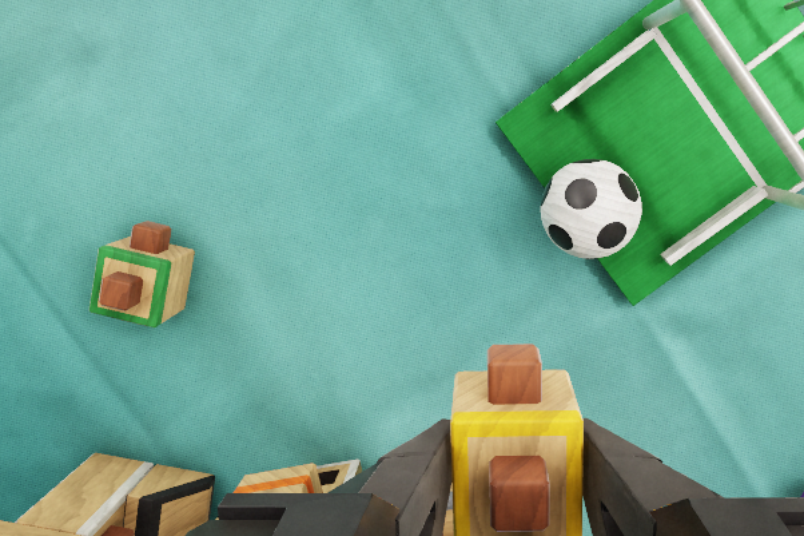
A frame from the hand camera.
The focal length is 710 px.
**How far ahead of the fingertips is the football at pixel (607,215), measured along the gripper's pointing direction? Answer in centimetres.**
11.6 cm.

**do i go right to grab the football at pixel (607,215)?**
Yep.

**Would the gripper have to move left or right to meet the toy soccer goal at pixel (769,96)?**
Right.

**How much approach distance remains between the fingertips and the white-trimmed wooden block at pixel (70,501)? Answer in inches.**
4.8 in.

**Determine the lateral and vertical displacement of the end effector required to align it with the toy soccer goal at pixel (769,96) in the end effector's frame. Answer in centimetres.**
Right: 12.5 cm and up: 9.0 cm.

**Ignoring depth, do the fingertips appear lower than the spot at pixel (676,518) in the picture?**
Nope.

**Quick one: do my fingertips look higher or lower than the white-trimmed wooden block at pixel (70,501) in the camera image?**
Higher.

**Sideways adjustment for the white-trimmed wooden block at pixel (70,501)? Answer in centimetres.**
Left: 19.6 cm.

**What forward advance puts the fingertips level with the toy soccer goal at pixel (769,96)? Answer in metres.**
0.162 m.

